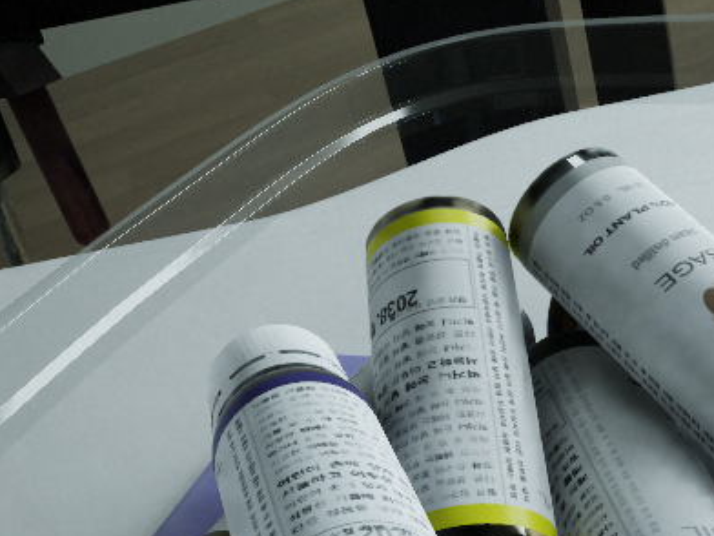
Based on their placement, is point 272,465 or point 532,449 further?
point 532,449

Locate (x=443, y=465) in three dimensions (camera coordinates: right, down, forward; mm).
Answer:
(12, 26, 166)

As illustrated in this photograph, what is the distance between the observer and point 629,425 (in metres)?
0.175

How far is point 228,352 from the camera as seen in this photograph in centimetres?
18.2

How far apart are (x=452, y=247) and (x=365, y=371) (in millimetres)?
29

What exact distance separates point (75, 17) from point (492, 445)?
465 millimetres

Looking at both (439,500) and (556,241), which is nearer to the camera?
(439,500)

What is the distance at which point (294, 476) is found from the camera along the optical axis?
0.479 feet

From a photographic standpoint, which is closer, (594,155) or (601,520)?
(601,520)

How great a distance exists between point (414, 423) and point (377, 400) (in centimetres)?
1.2

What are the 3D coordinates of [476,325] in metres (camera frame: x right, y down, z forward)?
(0.017, 0.008, 0.180)

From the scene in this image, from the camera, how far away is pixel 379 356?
18.5 centimetres

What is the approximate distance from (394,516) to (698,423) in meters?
0.056

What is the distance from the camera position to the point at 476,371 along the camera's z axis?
0.175 meters

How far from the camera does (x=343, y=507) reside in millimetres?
139

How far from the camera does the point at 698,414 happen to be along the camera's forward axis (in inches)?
6.80

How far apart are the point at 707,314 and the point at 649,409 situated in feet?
0.056

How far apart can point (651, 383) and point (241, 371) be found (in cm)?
5.9

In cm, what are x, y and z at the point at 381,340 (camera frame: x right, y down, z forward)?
(0.4, 1.1, 18.6)

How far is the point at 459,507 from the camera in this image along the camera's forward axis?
0.161 m

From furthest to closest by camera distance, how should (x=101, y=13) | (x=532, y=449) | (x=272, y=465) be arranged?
(x=101, y=13) → (x=532, y=449) → (x=272, y=465)

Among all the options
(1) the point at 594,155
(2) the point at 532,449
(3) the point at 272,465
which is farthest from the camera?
(1) the point at 594,155

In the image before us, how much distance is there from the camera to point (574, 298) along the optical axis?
0.190 meters
